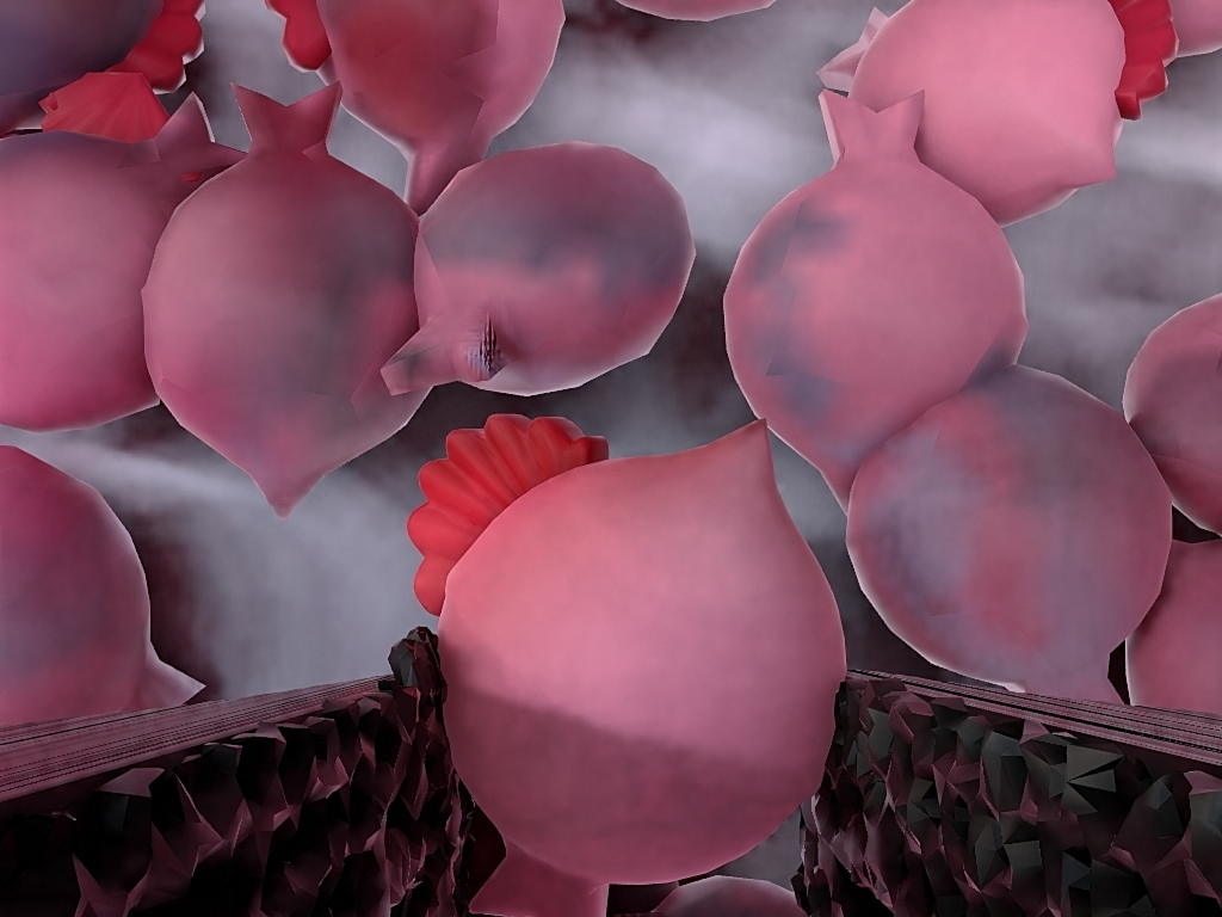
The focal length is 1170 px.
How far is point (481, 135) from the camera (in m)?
0.13
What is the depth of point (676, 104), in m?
0.16
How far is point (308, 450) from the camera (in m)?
0.12
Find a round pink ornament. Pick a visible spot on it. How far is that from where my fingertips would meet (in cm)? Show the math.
Where the fingertips would meet: pixel (630, 742), depth ~ 9.8 cm
Round pink ornament: pixel (581, 712), depth ~ 7.7 cm
Ahead = object depth - fingertip depth = 7.7 - 9.8 = -2.1 cm
Right of the fingertips ~ -0.4 cm
Down from the fingertips ~ -0.7 cm
Straight-line distance = sqrt(ahead**2 + right**2 + down**2) = sqrt((-2.1)**2 + (-0.4)**2 + (-0.7)**2) = 2.2 cm
